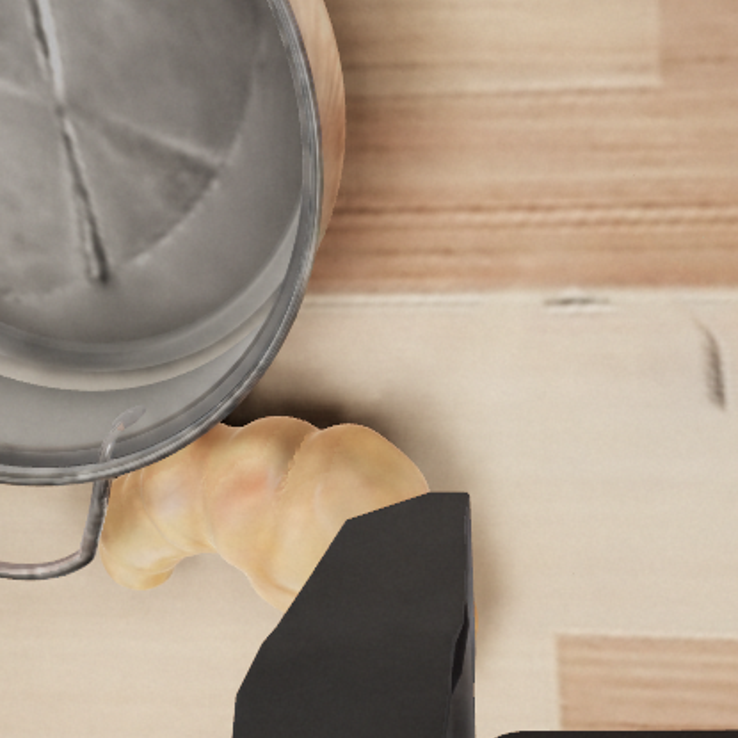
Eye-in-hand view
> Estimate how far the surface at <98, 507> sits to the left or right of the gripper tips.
Left: 7.0cm
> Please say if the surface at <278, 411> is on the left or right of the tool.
Left
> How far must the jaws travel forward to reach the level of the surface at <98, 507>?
Around 6.1cm
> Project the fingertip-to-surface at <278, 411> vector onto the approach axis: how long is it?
Around 8.5cm
